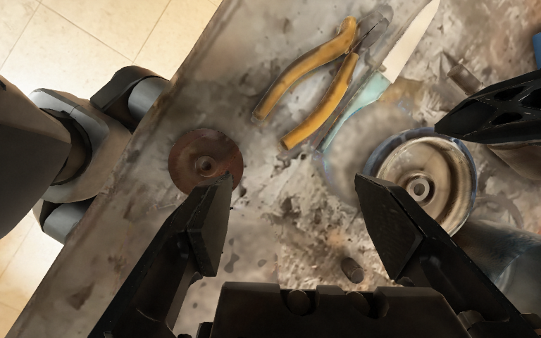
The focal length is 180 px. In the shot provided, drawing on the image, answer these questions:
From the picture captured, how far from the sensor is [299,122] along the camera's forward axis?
163 millimetres

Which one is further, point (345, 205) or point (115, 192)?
point (345, 205)

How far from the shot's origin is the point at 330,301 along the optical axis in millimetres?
27

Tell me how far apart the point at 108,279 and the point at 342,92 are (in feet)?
0.817

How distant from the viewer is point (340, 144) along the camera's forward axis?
170mm

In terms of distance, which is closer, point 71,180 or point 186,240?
point 186,240

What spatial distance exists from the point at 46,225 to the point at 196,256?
0.379m

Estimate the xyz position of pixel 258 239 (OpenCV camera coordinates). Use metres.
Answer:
(-0.011, 0.065, 0.169)

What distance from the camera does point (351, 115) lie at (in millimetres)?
162

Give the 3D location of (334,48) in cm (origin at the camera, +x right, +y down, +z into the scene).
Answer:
(5.1, -9.5, 14.5)

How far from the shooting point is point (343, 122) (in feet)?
0.554

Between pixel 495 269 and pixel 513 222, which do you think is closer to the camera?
pixel 495 269

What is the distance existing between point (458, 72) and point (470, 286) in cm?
18.6

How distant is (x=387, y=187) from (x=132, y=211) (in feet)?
0.591

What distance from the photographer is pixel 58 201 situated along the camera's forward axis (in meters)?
0.238

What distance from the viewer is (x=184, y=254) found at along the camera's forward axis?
0.061 m

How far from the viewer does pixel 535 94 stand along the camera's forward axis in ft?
0.230
